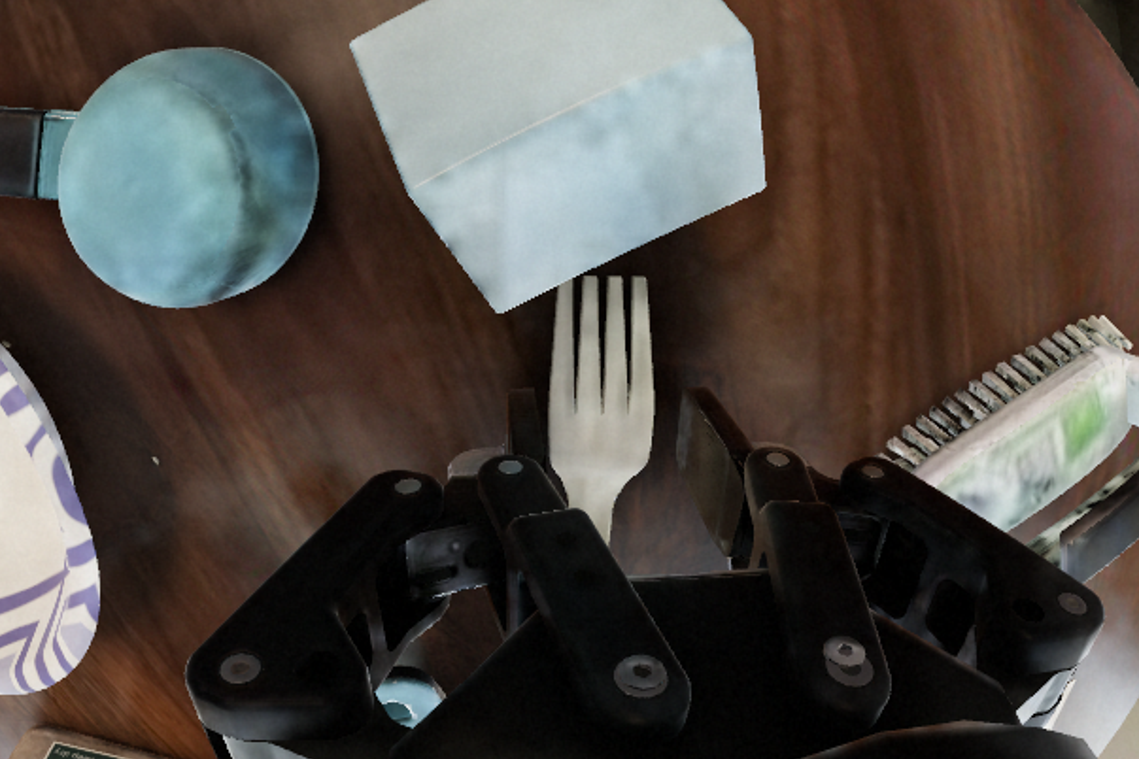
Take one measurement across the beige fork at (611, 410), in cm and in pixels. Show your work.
Actual size: about 2.6 cm
Opposite edges: (548, 410), (653, 410)
Size in the image = 653 - 548 = 105 px
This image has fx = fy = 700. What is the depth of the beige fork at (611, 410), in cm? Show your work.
Distance = focal length * actual size / size in the image = 700 * 2.6 / 105 = 17.3 cm
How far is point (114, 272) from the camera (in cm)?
13.0
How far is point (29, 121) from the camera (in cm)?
13.6
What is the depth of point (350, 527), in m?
0.11
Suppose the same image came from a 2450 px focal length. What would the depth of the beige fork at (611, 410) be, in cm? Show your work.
Distance = focal length * actual size / size in the image = 2450 * 2.6 / 105 = 60.7 cm
